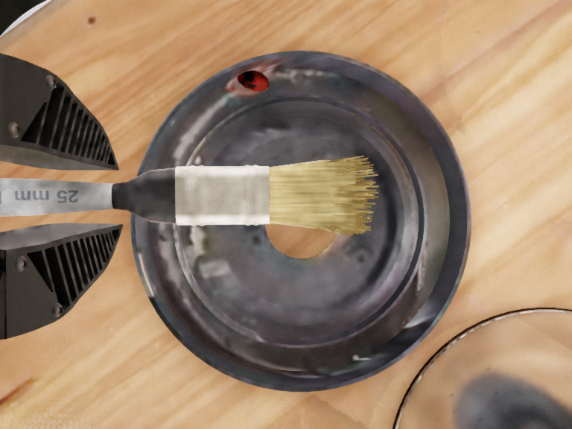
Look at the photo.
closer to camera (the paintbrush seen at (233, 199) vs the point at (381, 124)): the paintbrush seen at (233, 199)
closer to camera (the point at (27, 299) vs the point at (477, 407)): the point at (27, 299)
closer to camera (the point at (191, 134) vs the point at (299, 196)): the point at (299, 196)
